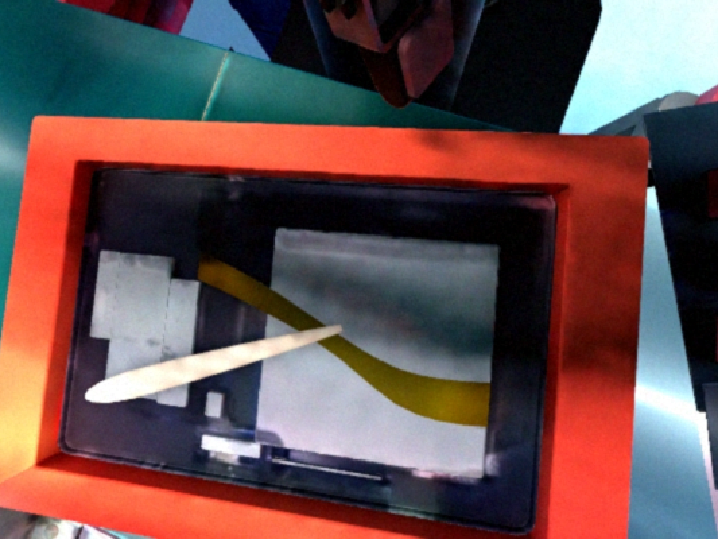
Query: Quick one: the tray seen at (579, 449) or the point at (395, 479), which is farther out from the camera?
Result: Probably the point at (395, 479).
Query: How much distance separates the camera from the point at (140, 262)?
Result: About 0.172 m.
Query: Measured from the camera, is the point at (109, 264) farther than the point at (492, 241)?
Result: Yes.
